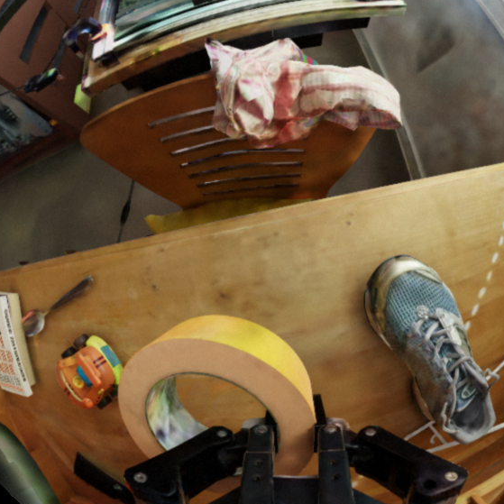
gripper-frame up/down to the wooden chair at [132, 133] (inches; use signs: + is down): -10.3
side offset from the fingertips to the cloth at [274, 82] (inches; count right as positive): -0.8
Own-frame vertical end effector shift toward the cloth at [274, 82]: up
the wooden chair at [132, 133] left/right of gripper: left
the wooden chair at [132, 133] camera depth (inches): 13.4
